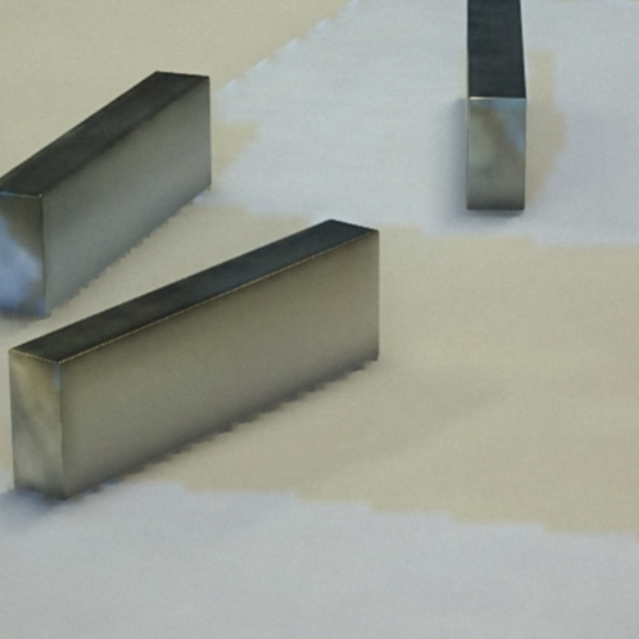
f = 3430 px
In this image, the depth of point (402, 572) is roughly 36.7 centimetres.
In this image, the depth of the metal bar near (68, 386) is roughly 38.1 centimetres.
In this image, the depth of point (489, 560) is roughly 37.0 centimetres.
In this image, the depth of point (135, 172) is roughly 46.6 centimetres.
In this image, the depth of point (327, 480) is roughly 39.1 centimetres.
